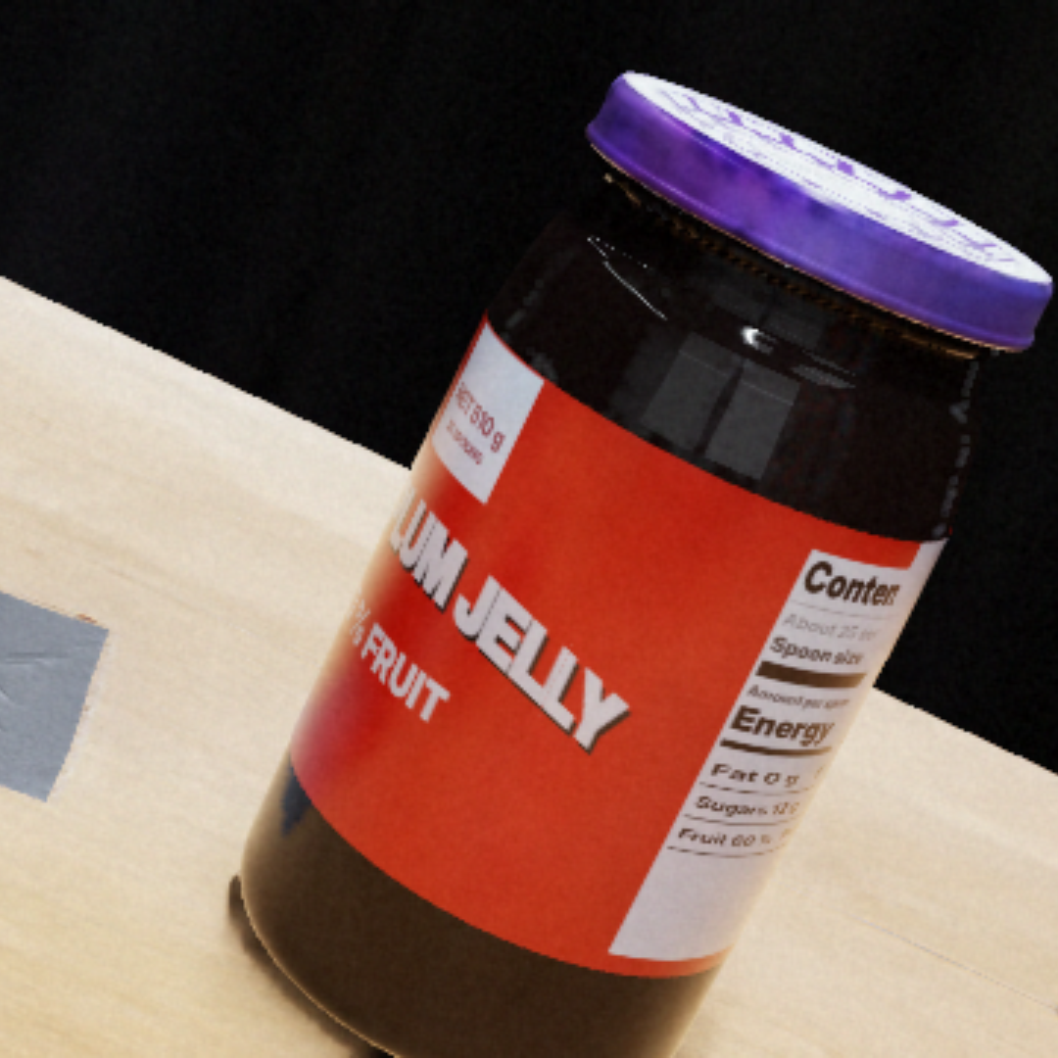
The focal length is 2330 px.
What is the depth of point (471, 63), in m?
0.853
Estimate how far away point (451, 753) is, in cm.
30.4
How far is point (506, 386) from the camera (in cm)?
30.2
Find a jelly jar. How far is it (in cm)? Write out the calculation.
Pixel: (697, 665)
Edges: (376, 546), (828, 766)
Apparent span = √((828 − 376)² + (766 − 546)²) = 503 px
Physical span ≈ 6.8 cm
Distance from the camera = focal length × physical span / apparent span = 2330 × 6.8 / 503 = 31.5 cm
